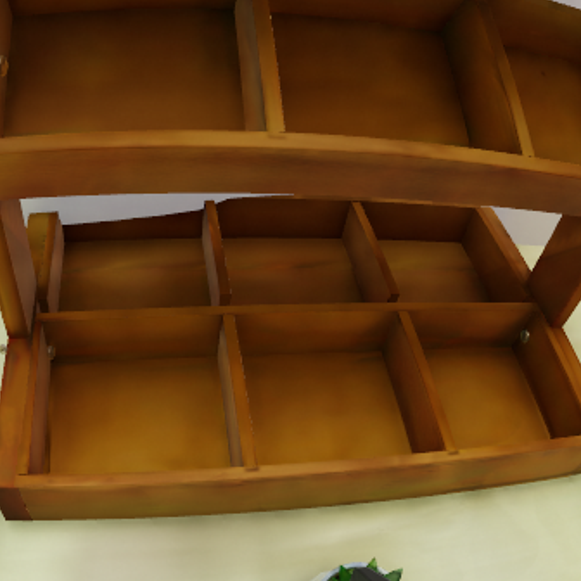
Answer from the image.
Question: What is the distance between the spot at pixel (448, 578) and the brown wooden divider rack near (284, 407), measured point to point?
Answer: Around 161 mm.

Question: The spot at pixel (108, 377) and the spot at pixel (99, 47): which one is nearer to the camera?
Answer: The closer one is the spot at pixel (99, 47).

Question: Less than 200 mm between the lens and the spot at pixel (102, 395)?
Answer: No

